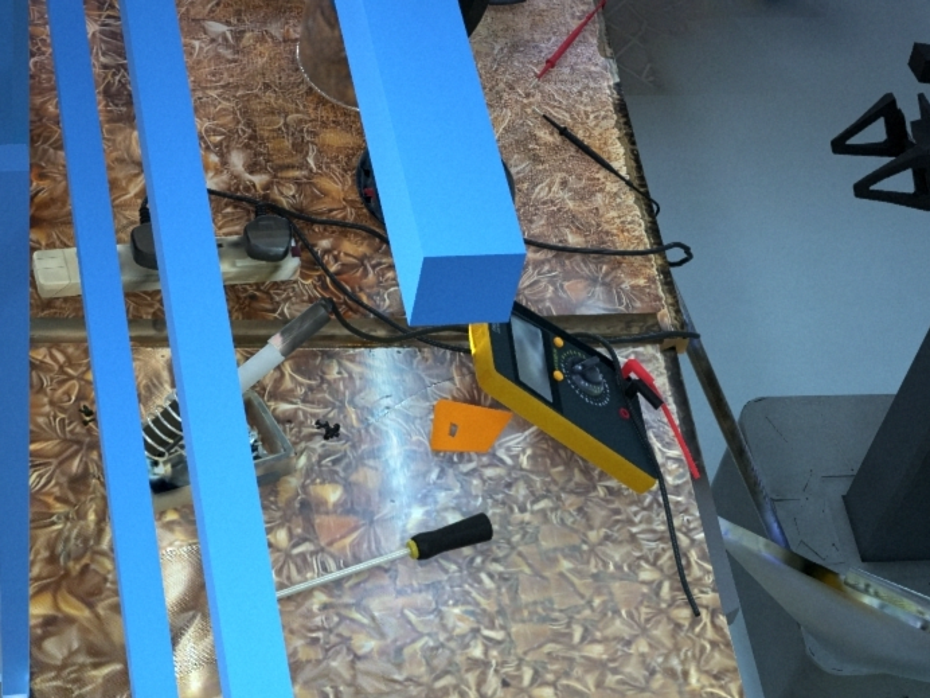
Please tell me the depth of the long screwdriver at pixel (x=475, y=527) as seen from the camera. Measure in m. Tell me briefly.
I'd estimate 2.03 metres.
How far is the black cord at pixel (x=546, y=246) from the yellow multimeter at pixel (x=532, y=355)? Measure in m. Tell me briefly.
Best guess: 0.28 metres.
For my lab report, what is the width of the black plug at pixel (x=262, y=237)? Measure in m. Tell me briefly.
Maybe 0.05 metres.
